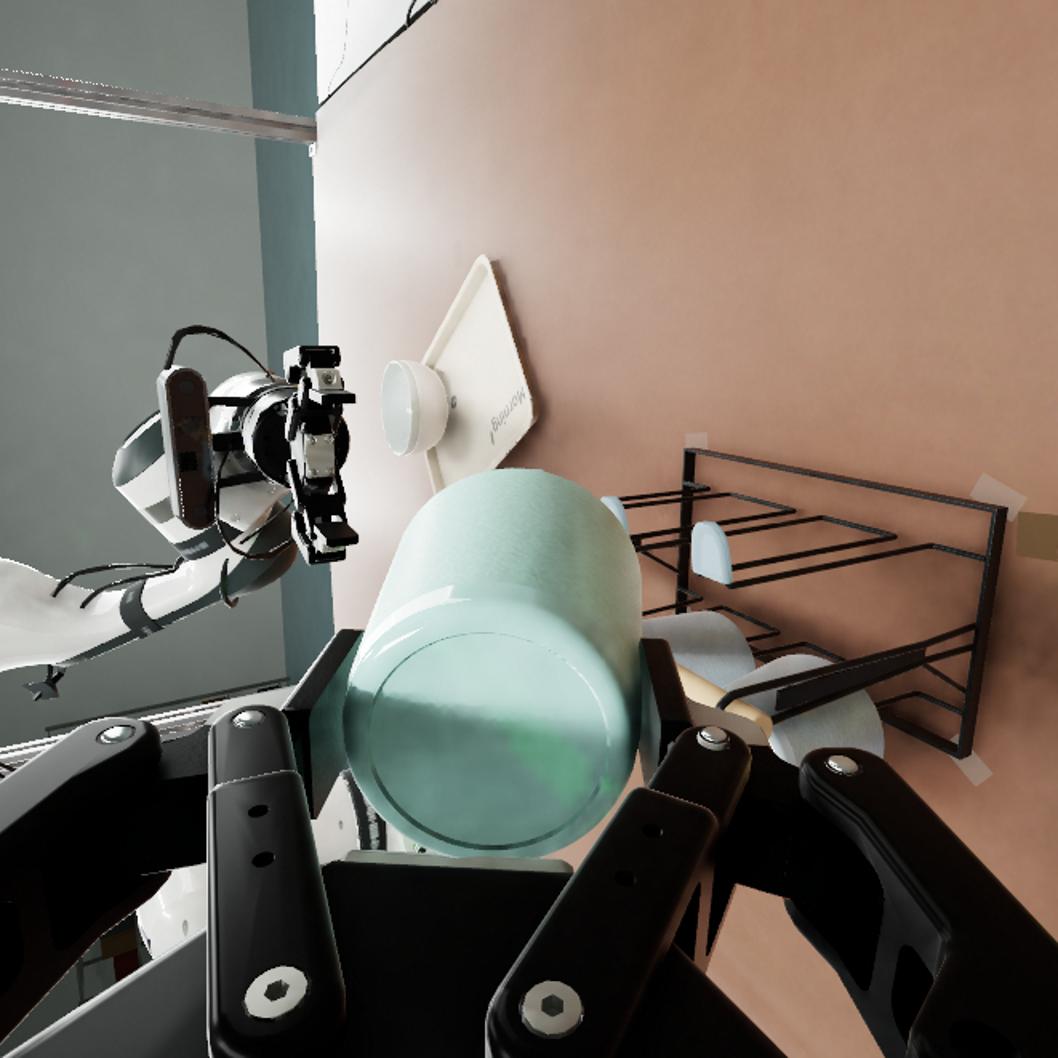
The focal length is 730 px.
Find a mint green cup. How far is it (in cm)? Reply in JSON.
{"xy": [456, 674], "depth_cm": 13.6}
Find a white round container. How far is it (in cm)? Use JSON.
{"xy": [407, 408], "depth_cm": 99.1}
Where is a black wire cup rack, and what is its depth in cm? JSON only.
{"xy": [889, 665], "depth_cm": 33.6}
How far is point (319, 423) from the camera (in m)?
0.52
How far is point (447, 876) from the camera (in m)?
0.09
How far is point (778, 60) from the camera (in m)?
0.45
